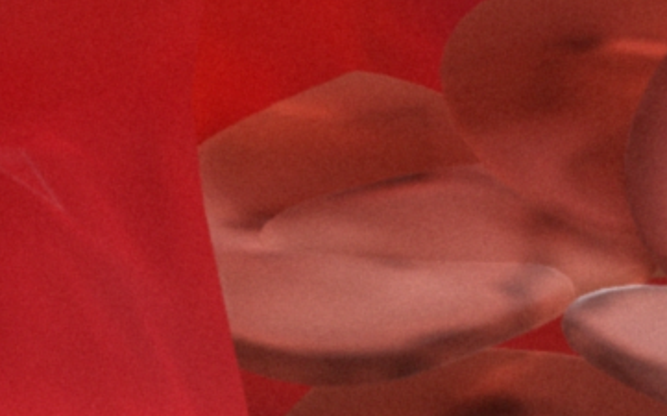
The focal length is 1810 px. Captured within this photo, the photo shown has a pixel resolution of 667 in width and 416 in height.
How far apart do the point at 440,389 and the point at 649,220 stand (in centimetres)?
3.7

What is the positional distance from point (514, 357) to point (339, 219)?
0.101ft

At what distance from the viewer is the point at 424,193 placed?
23.6cm

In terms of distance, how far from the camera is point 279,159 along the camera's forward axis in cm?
25.6

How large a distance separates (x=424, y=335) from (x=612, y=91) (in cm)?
8.2

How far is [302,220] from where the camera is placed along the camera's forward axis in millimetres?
228

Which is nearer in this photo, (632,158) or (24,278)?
(24,278)

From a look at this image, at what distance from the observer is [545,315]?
0.197 m

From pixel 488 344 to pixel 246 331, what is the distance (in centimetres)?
2.6

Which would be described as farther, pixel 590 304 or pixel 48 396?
pixel 590 304

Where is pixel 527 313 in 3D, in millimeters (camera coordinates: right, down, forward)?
(21, 11, 193)

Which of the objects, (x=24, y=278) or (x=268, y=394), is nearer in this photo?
(x=24, y=278)

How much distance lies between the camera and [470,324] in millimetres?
186

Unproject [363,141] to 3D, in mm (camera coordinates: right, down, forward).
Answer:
(4, -10, 262)

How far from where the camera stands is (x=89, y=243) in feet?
0.329

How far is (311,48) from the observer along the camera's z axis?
0.277 metres

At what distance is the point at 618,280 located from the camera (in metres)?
0.217
